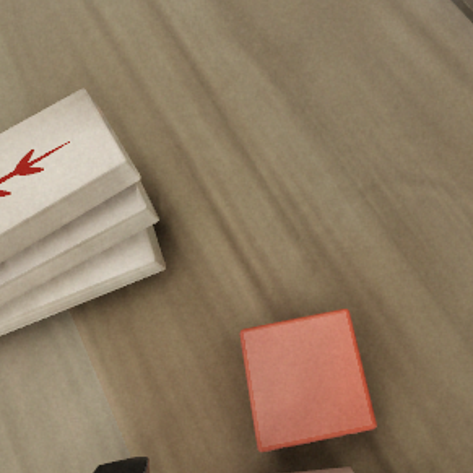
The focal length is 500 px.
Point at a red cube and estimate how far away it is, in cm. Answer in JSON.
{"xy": [321, 387], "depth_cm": 12.3}
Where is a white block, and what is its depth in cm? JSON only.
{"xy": [47, 184], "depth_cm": 13.1}
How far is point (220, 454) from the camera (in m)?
0.144
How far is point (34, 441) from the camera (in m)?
0.148
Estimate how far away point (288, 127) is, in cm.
18.1
